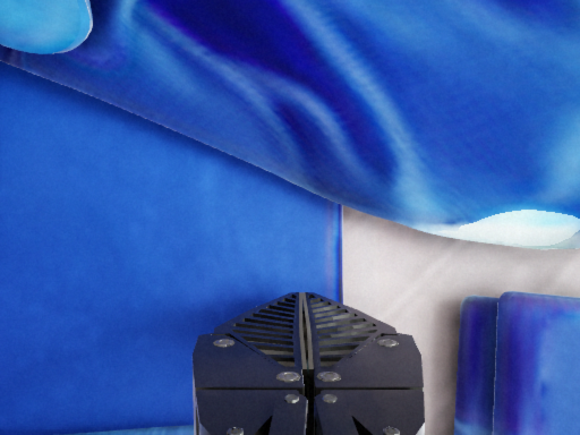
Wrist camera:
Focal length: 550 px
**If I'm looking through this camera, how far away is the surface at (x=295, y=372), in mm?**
128 mm

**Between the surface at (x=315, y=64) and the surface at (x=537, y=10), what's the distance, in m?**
0.083 m

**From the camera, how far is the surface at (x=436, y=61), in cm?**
18.8 cm

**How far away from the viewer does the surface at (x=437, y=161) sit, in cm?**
19.1 cm

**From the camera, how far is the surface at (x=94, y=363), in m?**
0.193 m

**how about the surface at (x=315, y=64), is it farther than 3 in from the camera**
yes

